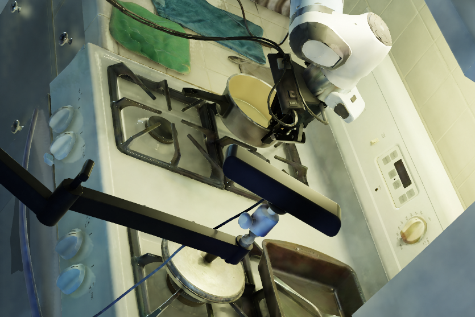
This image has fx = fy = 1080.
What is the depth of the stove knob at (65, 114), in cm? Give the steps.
True span ≈ 5.7 cm
Edge pixels: (51, 128), (73, 107)
Apparent span = √((73 - 51)² + (128 - 107)²) = 30 px
Distance = focal length · true span / apparent span = 1080 · 5.7 / 30 = 205.2 cm
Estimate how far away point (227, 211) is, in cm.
203.1
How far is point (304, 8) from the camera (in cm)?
190.6
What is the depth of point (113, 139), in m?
1.988
